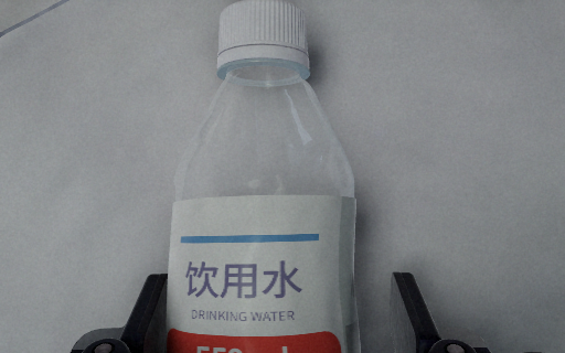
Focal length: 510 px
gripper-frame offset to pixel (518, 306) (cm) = right by 10 / down by 2 / forward by 1
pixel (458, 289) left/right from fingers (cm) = right by 7
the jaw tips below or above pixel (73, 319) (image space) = above
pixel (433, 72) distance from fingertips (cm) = 10
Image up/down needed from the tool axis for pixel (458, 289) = down
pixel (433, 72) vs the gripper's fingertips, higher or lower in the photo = higher
